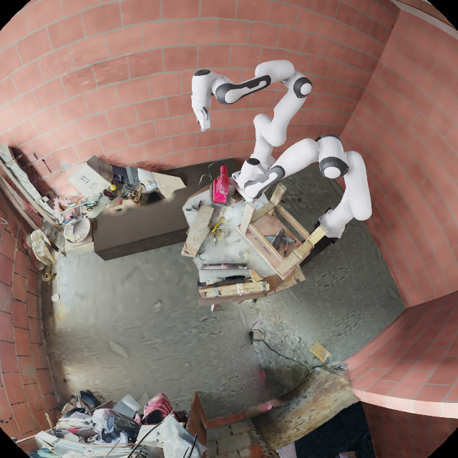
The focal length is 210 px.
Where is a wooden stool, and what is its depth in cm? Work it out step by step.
Pixel: (247, 229)
Edges: (259, 208), (306, 256)
Size in pixels = √((306 − 259)² + (256 − 208)²) = 67 px
Real size ≈ 35.3 cm
Distance = focal length × real size / size in pixels = 210 × 35.3 / 67 = 110.6 cm
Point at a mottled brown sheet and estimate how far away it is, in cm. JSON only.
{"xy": [300, 408], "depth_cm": 111.6}
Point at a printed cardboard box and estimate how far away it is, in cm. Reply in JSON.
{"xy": [97, 174], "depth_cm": 154.5}
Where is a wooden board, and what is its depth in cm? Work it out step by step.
Pixel: (201, 226)
Edges: (189, 227), (206, 236)
Size in pixels = √((206 − 189)² + (236 − 227)²) = 19 px
Real size ≈ 10.9 cm
Distance = focal length × real size / size in pixels = 210 × 10.9 / 19 = 120.5 cm
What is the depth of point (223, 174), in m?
1.156
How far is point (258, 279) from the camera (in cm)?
102.0
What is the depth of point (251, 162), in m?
0.995
